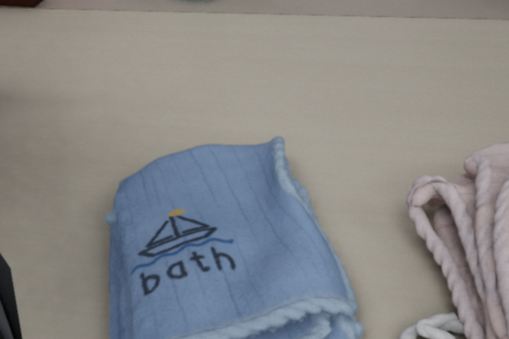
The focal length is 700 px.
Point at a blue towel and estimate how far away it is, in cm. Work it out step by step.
Position in the image: (199, 267)
Opposite edges: (109, 315), (323, 230)
Size in pixels = sqrt((323 - 109)**2 + (315 - 230)**2) = 230 px
Physical size ~ 12.0 cm
Depth = focal length * physical size / size in pixels = 700 * 12.0 / 230 = 36.5 cm
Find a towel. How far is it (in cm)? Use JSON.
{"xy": [470, 242], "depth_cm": 34.4}
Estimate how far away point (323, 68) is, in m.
0.57
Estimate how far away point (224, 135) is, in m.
0.51
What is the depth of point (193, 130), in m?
0.52
